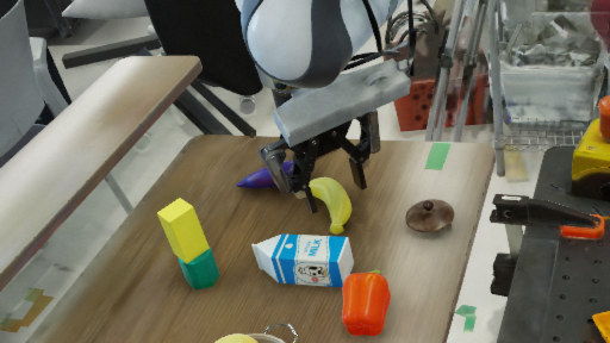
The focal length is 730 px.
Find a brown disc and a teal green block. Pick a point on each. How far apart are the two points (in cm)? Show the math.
Brown disc: at (421, 220), depth ≈ 81.8 cm
Teal green block: at (200, 268), depth ≈ 80.9 cm
Offset in the image plane ≈ 25.0 cm
Depth offset = 81.8 - 80.9 = 0.9 cm
Total distance = √(offset in the image plane² + depth offset²) = √(25.0² + 0.9²) = 25.0 cm
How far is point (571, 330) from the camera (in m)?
0.639
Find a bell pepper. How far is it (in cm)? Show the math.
Location: (356, 316)
Edges: (366, 273), (366, 334)
Size in the image = 334 - 273 = 61 px
Actual size ≈ 6.0 cm
Depth = focal length · actual size / size in the image = 730 · 6.0 / 61 = 71.8 cm
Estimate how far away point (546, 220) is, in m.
0.741
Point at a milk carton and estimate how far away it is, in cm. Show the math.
Location: (278, 261)
Edges: (256, 258), (353, 262)
Size in the image = √((353 - 256)² + (262 - 258)²) = 97 px
Actual size ≈ 11.0 cm
Depth = focal length · actual size / size in the image = 730 · 11.0 / 97 = 82.8 cm
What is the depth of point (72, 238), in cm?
215.9
